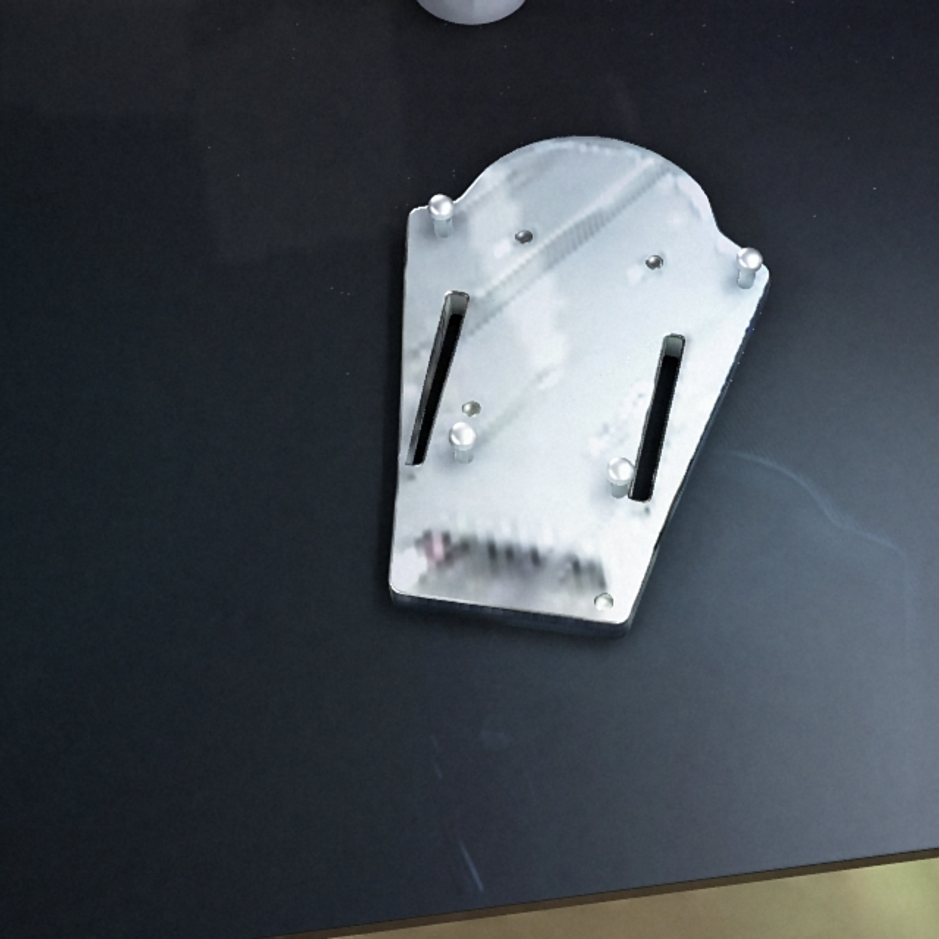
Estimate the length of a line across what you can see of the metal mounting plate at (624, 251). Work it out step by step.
True size ≈ 15.9 cm
Edges: (402, 359), (721, 404)
Apparent size = √((721 − 402)² + (404 − 359)²) = 322 px
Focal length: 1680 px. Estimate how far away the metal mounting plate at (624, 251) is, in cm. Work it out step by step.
Distance = focal length × true size / apparent size = 1680 × 15.9 / 322 = 83.0 cm
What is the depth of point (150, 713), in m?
0.755
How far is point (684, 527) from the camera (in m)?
0.822
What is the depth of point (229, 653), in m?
0.771
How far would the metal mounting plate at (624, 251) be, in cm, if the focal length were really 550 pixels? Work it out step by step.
Distance = focal length × true size / apparent size = 550 × 15.9 / 322 = 27.2 cm
